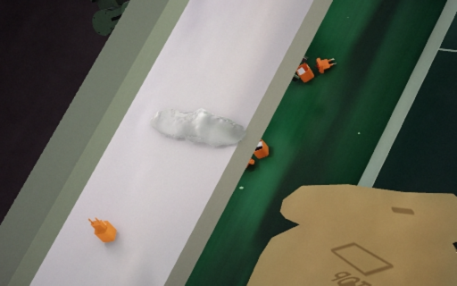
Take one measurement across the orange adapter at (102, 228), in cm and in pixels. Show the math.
Real size ≈ 6.2 cm
Endpoints: (94, 220), (114, 240)
Size in pixels = √((114 - 94)² + (240 - 220)²) = 28 px
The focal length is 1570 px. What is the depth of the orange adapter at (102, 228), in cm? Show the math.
Depth = focal length × real size / size in pixels = 1570 × 6.2 / 28 = 347.6 cm
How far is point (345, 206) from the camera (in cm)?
367.2
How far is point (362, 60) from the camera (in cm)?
405.9
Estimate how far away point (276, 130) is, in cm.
406.6
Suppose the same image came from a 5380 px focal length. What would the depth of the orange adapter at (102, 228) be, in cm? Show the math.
Depth = focal length × real size / size in pixels = 5380 × 6.2 / 28 = 1191.3 cm
